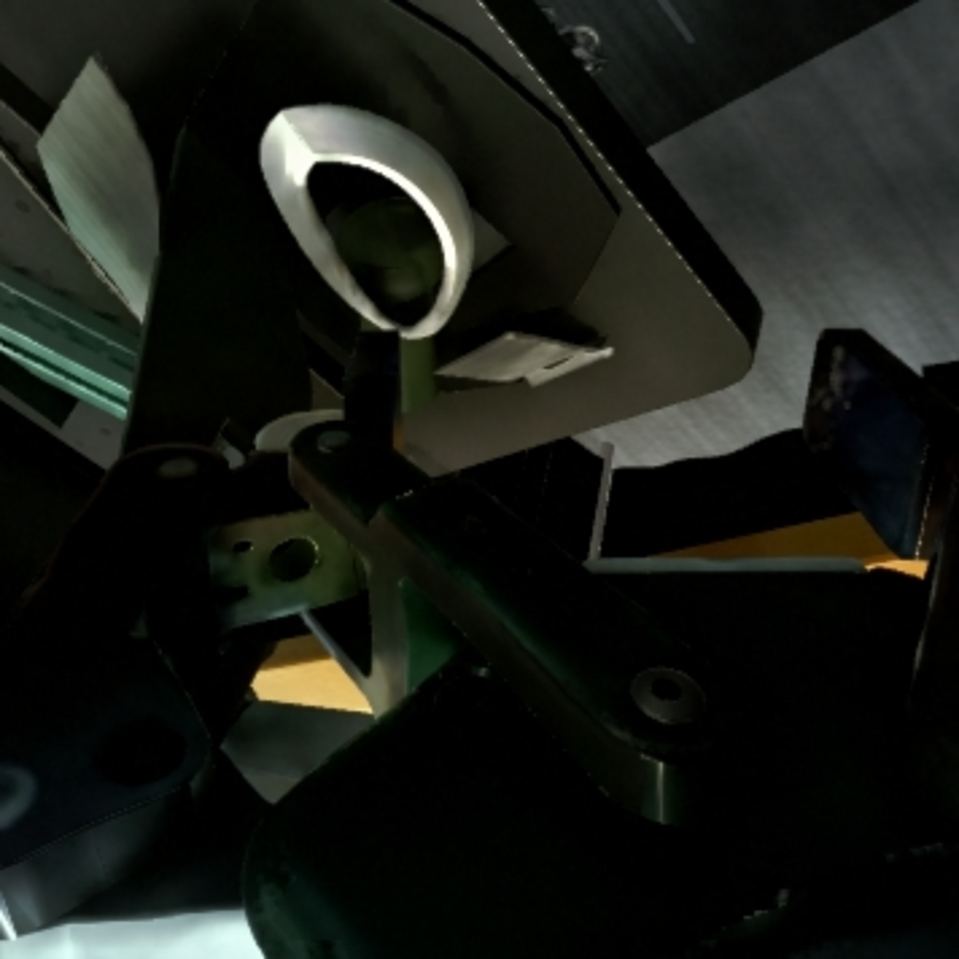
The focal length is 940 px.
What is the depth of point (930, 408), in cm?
13.0
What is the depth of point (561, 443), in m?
1.645
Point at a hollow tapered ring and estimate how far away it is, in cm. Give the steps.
Pixel: (429, 235)
Endpoints: (323, 276), (462, 190)
Apparent size = √((462 - 323)² + (276 - 190)²) = 163 px
Actual size ≈ 5.2 cm
Depth = focal length × actual size / apparent size = 940 × 5.2 / 163 = 30.0 cm
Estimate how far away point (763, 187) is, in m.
1.261
